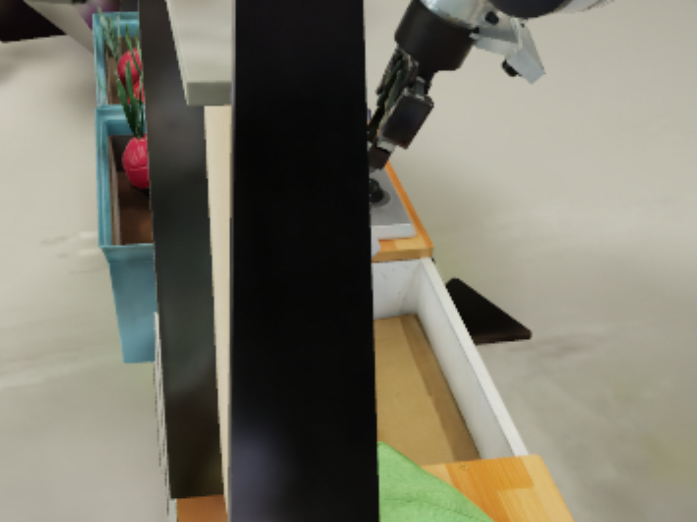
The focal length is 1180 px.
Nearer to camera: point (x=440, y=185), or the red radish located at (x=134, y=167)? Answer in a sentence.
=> In the depth comparison of point (x=440, y=185) and the red radish located at (x=134, y=167), the closer one is the red radish located at (x=134, y=167).
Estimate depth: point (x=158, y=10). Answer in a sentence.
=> The estimated depth of point (x=158, y=10) from the camera is 2.3 ft.
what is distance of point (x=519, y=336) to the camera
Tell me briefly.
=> The distance between the lens and point (x=519, y=336) is 6.8 ft.
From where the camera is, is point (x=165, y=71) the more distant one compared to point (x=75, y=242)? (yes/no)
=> no
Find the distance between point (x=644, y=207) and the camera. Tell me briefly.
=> Looking through the camera, point (x=644, y=207) is about 8.2 ft away.
